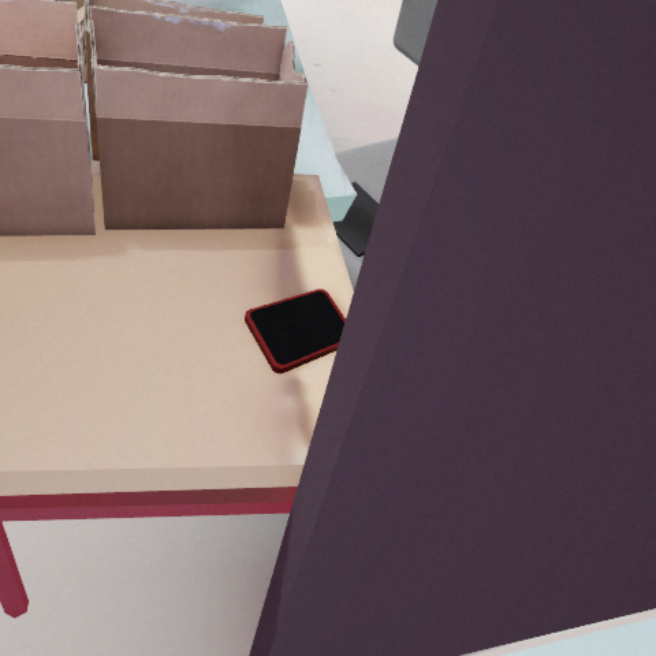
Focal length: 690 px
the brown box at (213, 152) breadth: 19.8 cm
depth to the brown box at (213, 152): 71.7 cm
